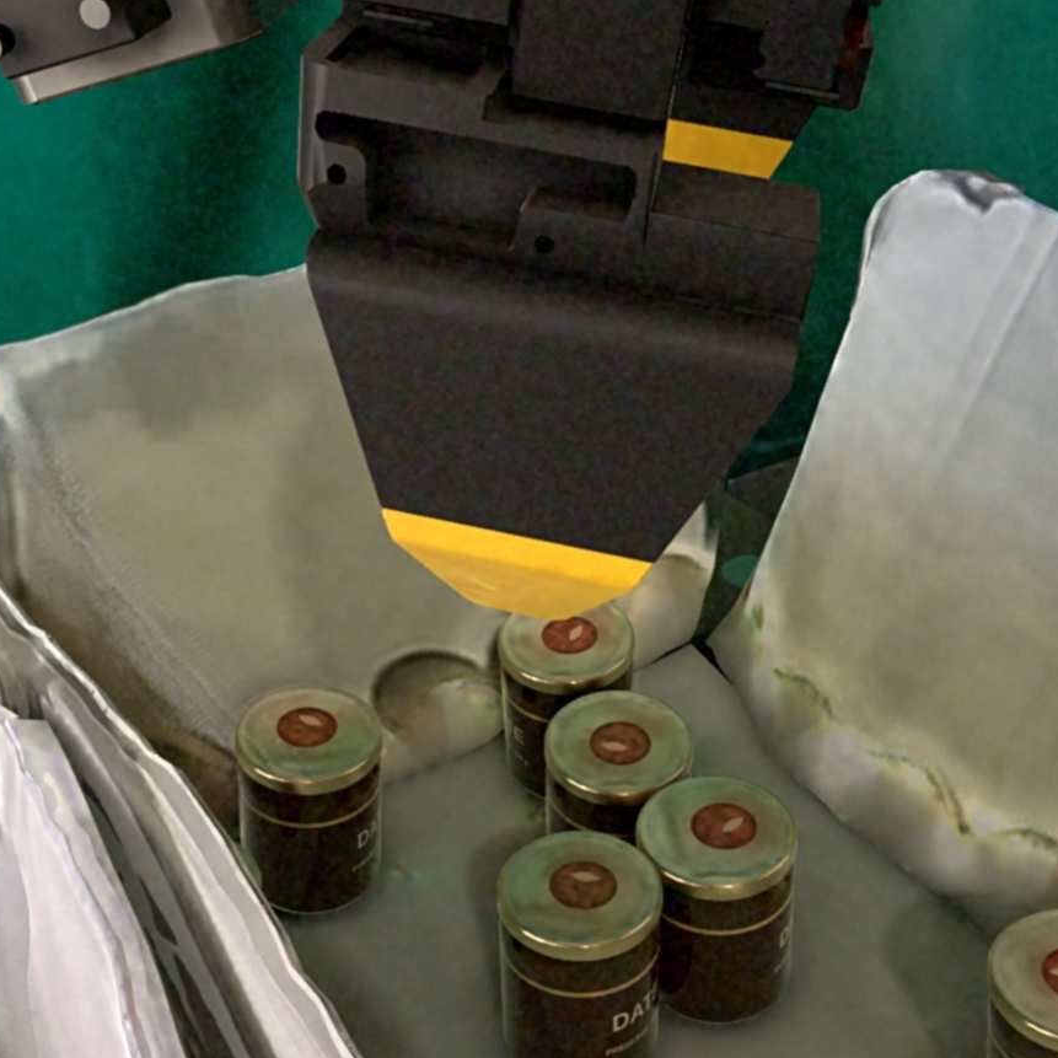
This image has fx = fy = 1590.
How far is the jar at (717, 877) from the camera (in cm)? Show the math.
Real size ≈ 7.7 cm
Opposite edges: (717, 775), (717, 1023)
Size in the image = 1023 - 775 = 248 px
Depth = focal length · real size / size in the image = 1590 · 7.7 / 248 = 49.4 cm
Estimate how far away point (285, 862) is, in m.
0.53
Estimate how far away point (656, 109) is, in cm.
18.3
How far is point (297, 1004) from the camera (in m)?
0.24
